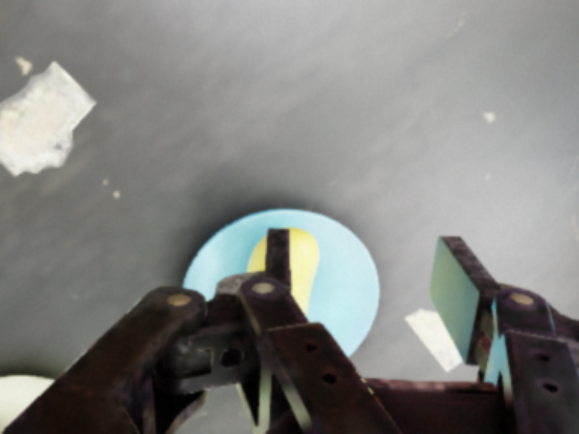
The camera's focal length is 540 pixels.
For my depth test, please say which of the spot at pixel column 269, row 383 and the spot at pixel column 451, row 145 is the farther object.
the spot at pixel column 451, row 145

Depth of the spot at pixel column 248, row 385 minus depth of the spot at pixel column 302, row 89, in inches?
-4.8 in

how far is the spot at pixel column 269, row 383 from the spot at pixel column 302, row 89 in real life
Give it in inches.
6.7 in

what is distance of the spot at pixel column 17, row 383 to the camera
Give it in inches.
10.4 in

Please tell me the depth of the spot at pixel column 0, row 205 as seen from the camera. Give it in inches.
9.5 in

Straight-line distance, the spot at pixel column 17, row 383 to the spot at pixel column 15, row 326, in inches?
1.1 in

